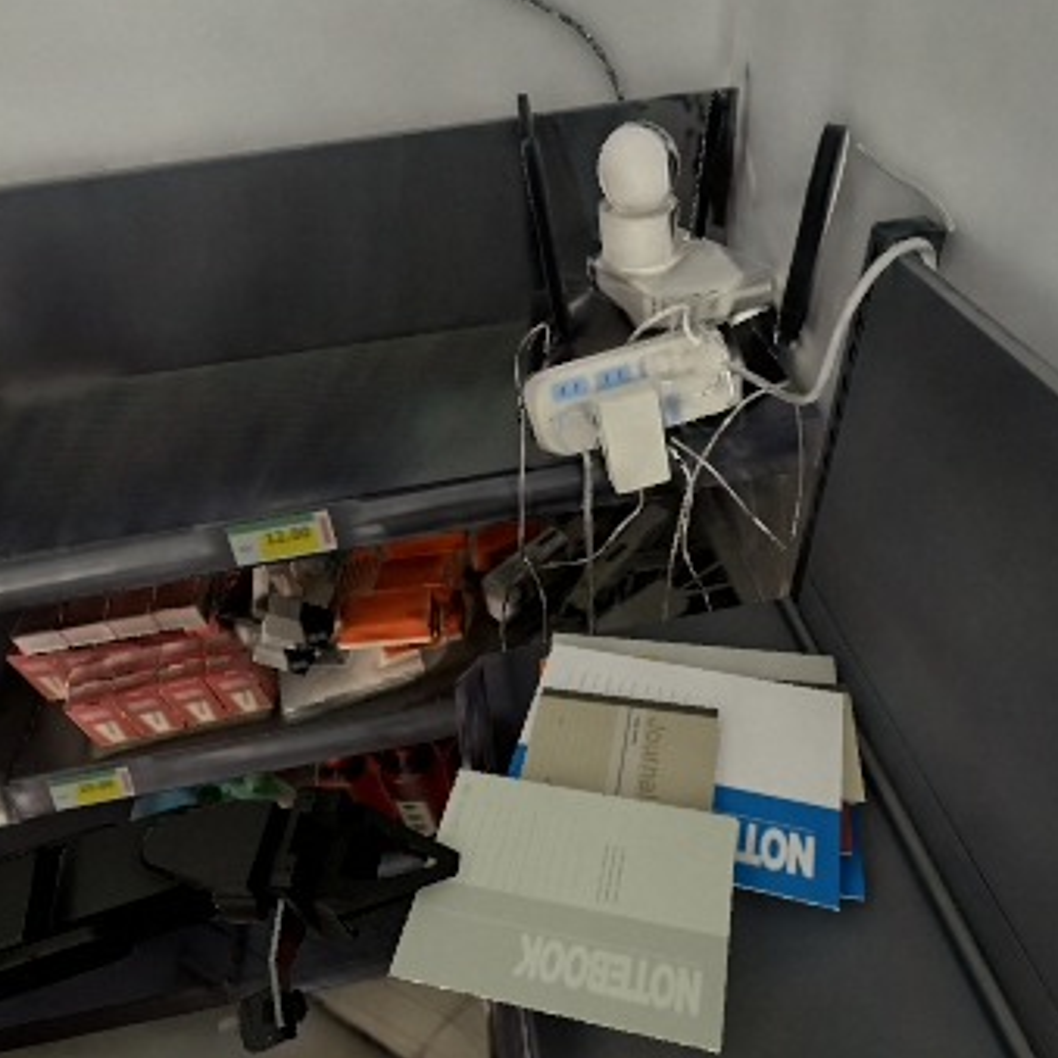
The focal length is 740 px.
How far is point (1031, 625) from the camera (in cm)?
39.5
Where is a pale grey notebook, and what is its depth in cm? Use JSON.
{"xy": [522, 891], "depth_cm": 47.4}
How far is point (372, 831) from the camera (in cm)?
49.5
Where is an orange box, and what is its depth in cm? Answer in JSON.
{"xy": [369, 622], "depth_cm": 85.0}
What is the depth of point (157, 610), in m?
0.835
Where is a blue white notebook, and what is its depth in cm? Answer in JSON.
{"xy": [800, 809], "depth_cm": 53.8}
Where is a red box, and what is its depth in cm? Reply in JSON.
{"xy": [244, 691], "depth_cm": 84.4}
